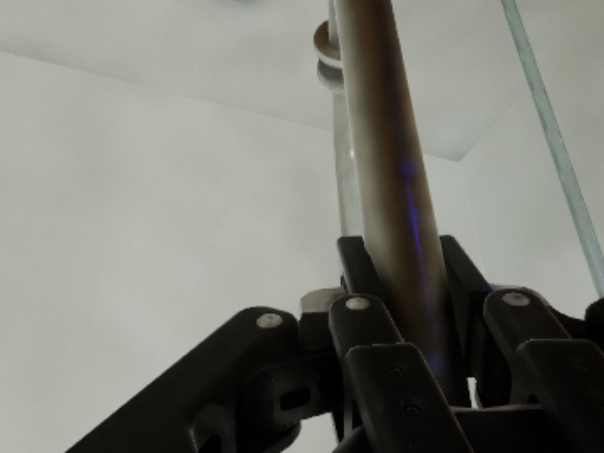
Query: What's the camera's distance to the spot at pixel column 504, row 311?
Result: 125 millimetres.
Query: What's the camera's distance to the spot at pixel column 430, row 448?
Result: 82 millimetres.
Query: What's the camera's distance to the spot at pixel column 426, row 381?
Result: 96 millimetres.
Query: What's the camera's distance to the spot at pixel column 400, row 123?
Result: 172 millimetres.
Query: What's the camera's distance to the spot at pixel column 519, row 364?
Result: 109 millimetres.
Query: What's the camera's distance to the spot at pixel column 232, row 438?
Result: 108 millimetres.
